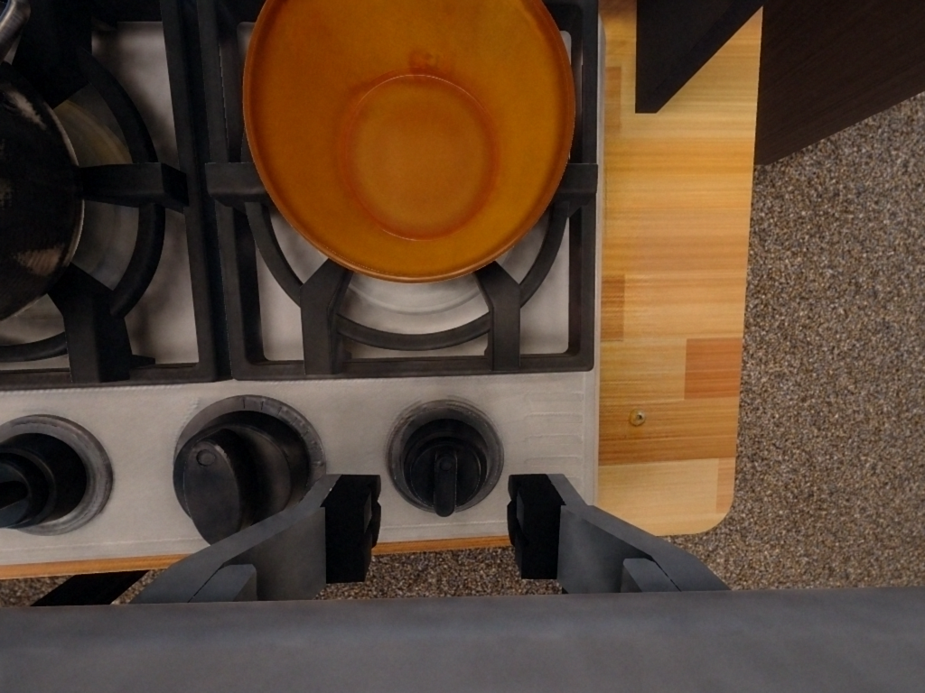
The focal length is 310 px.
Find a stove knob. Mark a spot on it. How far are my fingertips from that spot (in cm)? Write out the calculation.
Where the fingertips would meet: at (444, 496), depth ≈ 8.7 cm
Stove knob: at (433, 463), depth ≈ 11.5 cm
Ahead = object depth - fingertip depth = 11.5 - 8.7 = 2.8 cm
Right of the fingertips ≈ -0.6 cm
Down from the fingertips ≈ 0.1 cm
Total distance = √(ahead² + right² + down²) = √(2.8² + (-0.6)² + 0.1²) = 2.9 cm
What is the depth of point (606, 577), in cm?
6.0
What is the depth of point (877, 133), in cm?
67.5
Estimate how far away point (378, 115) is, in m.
0.097
